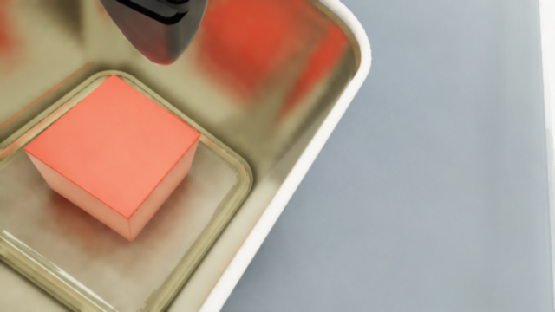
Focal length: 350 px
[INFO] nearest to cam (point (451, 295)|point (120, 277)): point (120, 277)
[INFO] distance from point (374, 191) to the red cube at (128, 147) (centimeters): 10.4
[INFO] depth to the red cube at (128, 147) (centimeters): 8.9
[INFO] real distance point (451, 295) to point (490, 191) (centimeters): 6.4
